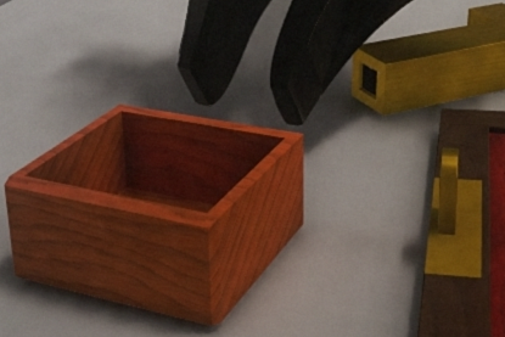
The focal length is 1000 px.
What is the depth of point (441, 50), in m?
0.330
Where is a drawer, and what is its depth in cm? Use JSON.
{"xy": [172, 215], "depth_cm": 21.1}
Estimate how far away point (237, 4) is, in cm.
29.7
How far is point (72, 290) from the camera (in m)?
0.229
